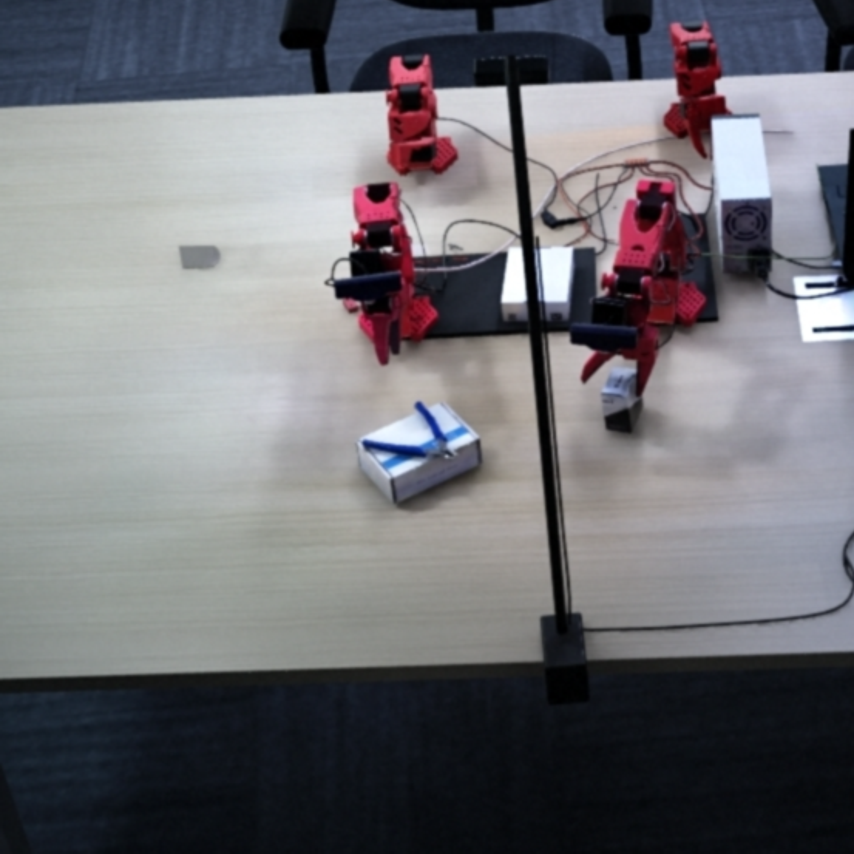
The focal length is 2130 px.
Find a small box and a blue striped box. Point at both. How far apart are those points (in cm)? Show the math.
Small box: at (621, 382), depth ≈ 279.8 cm
Blue striped box: at (386, 476), depth ≈ 270.6 cm
Offset in the image plane ≈ 32.3 cm
Depth offset = 279.8 - 270.6 = 9.2 cm
Total distance = sqrt(offset in the image plane^2 + depth offset^2) = sqrt(32.3^2 + 9.2^2) = 33.6 cm
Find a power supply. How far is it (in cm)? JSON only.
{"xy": [738, 158], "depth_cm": 305.9}
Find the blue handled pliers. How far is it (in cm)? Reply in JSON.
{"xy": [413, 453], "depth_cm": 272.5}
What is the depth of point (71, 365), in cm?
299.1
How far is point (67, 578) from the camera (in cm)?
265.8
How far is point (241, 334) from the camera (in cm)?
302.6
